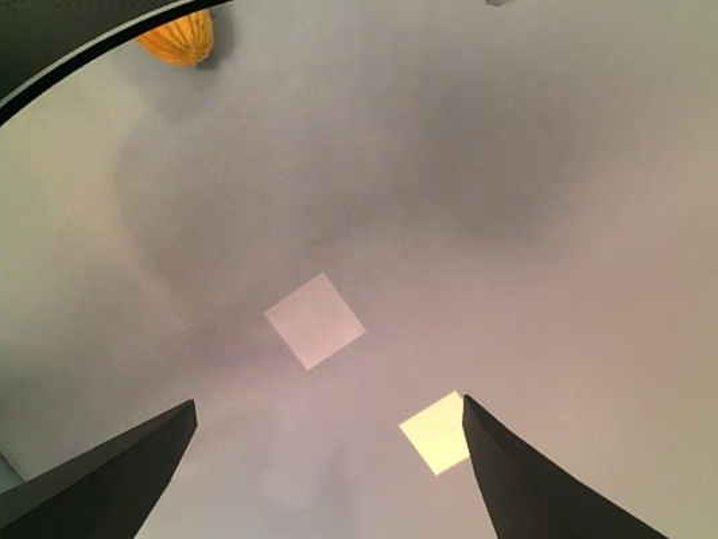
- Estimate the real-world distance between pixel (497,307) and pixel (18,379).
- 41.0 centimeters
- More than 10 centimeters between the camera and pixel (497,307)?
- yes
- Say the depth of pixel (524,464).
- 6.5 centimeters
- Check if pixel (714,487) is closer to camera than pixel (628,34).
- no
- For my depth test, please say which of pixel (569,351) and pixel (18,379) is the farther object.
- pixel (18,379)
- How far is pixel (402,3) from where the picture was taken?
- 21.4 centimeters
